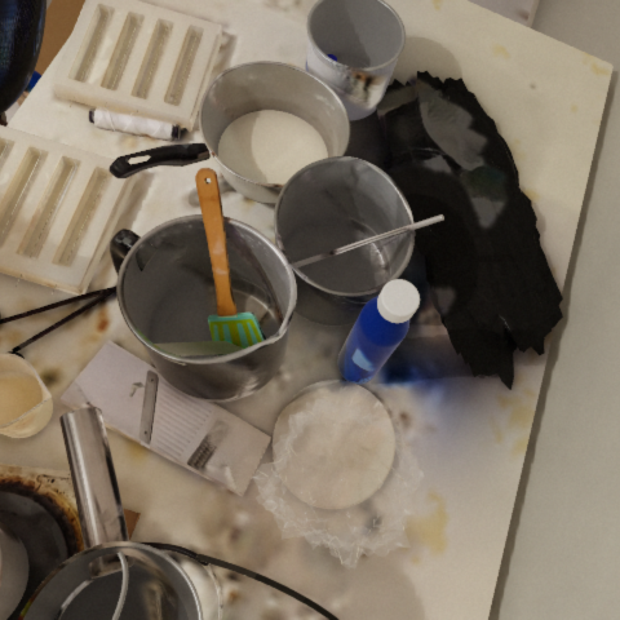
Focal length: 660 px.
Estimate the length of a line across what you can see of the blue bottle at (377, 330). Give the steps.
Actual span ≈ 5.2 cm
Edge pixels: (356, 319), (400, 343)
Span in the image = √((400 − 356)² + (343 − 319)²) = 50 px
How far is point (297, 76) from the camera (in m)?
0.876
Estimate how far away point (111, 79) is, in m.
0.886
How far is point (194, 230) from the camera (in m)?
0.722
